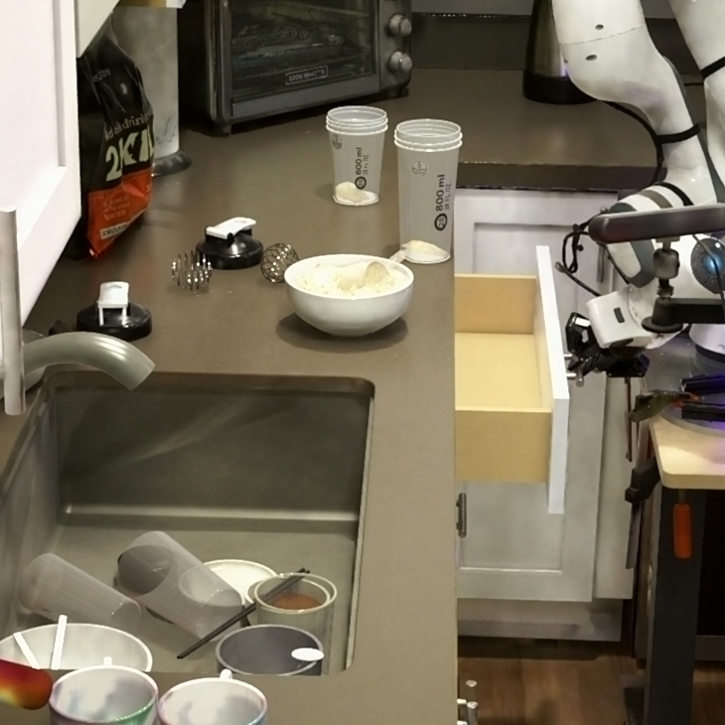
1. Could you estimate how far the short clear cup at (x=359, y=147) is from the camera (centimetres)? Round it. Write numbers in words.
three hundred twenty centimetres
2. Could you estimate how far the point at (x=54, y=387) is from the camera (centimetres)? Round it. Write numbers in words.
two hundred sixty centimetres
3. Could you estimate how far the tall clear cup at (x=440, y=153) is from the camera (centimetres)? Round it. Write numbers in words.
two hundred ninety-two centimetres
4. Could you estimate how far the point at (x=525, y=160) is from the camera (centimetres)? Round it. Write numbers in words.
three hundred forty-eight centimetres
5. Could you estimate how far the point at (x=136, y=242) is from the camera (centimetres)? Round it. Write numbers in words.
three hundred six centimetres
